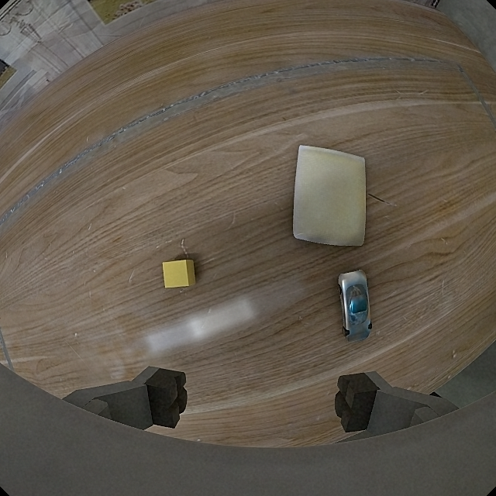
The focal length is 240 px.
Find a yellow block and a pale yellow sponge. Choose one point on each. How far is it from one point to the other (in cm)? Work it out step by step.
Yellow block: at (177, 277), depth ≈ 21.5 cm
Pale yellow sponge: at (339, 202), depth ≈ 22.0 cm
Gap in the image plane ≈ 17.3 cm
Depth gap = 22.0 - 21.5 = 0.5 cm
Total distance = sqrt(gap in the image plane^2 + depth gap^2) = sqrt(17.3^2 + 0.5^2) = 17.3 cm
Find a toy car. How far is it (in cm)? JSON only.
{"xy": [353, 310], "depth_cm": 21.1}
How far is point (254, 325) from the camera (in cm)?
23.3
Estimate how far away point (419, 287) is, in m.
0.225
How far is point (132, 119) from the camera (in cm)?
25.7
